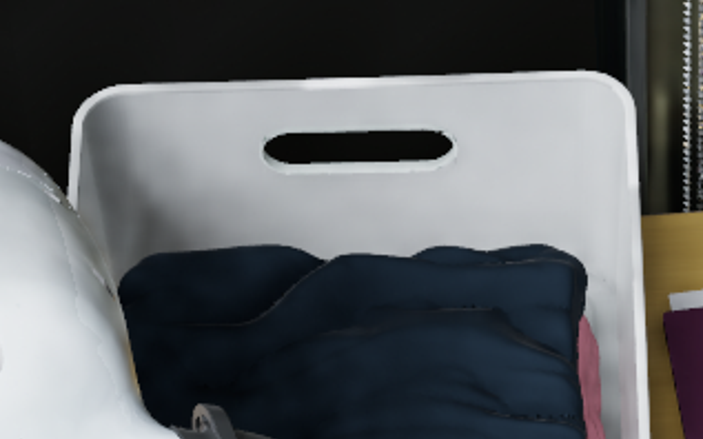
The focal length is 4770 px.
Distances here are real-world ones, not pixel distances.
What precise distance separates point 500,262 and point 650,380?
16.0cm

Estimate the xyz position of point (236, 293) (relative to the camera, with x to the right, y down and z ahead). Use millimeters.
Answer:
(-58, 37, 2392)

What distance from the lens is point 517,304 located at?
2391mm

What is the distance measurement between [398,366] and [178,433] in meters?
0.762

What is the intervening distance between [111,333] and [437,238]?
95.7 centimetres

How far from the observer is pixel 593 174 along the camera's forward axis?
250.7 centimetres

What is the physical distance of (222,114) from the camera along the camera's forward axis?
8.113ft

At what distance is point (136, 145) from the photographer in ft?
8.177

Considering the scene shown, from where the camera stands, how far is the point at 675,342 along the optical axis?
2533 mm

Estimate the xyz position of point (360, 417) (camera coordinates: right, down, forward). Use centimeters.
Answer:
(0.4, 9.7, 233.6)

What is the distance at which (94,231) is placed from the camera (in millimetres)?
2476

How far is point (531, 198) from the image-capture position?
8.283 feet

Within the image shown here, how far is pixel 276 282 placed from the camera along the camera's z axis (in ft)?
7.872

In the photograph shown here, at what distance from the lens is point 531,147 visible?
249.3cm

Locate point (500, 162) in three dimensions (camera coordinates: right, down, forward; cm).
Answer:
(7.8, -3.0, 250.2)
